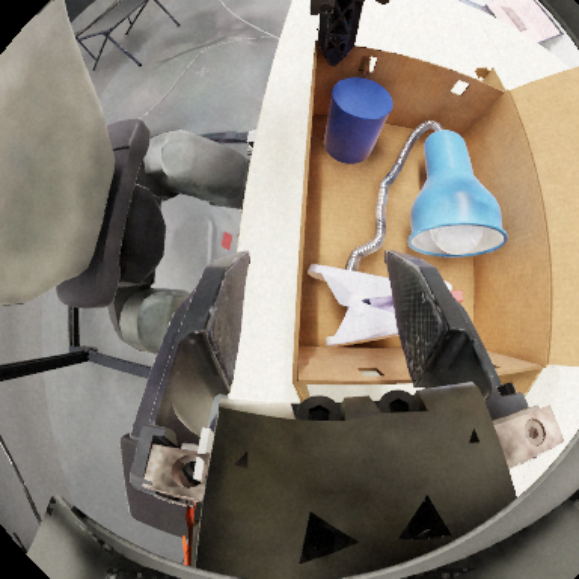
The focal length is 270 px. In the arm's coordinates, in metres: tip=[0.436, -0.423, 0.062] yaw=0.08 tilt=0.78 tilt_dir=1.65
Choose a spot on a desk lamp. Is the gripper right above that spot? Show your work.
Desk lamp: at (444, 210)
Spot straight below the gripper: (307, 283)
Error right in the picture ≈ 0.097 m
Error up in the picture ≈ 0.047 m
Picture right, in the arm's axes = (cos(yaw), sin(yaw)) = (cos(0.08), sin(0.08)) = (0.997, 0.080)
Picture up, in the arm's axes = (-sin(yaw), cos(yaw)) = (-0.080, 0.997)
Move = error right × picture right + error up × picture up = 0.097 × (0.997, 0.080) + 0.047 × (-0.080, 0.997) = (0.093, 0.055) m
Goal = tip + move = (0.436, -0.423) + (0.093, 0.055) = (0.529, -0.368) m
Length of the move = √(0.093² + 0.055²) = 0.108 m
Lined up (within 0.02 m)? 0.108 ≥ 0.02, so no
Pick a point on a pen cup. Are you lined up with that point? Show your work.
Pen cup: at (358, 113)
Spot straight below the gripper: (307, 283)
Error right in the picture ≈ 0.036 m
Error up in the picture ≈ 0.124 m
Picture right, in the arm's axes = (cos(yaw), sin(yaw)) = (cos(0.08), sin(0.08)) = (0.997, 0.080)
Picture up, in the arm's axes = (-sin(yaw), cos(yaw)) = (-0.080, 0.997)
Move = error right × picture right + error up × picture up = 0.036 × (0.997, 0.080) + 0.124 × (-0.080, 0.997) = (0.026, 0.127) m
Goal = tip + move = (0.436, -0.423) + (0.026, 0.127) = (0.462, -0.296) m
Length of the move = √(0.026² + 0.127²) = 0.130 m
Lined up (within 0.02 m)? 0.130 ≥ 0.02, so no
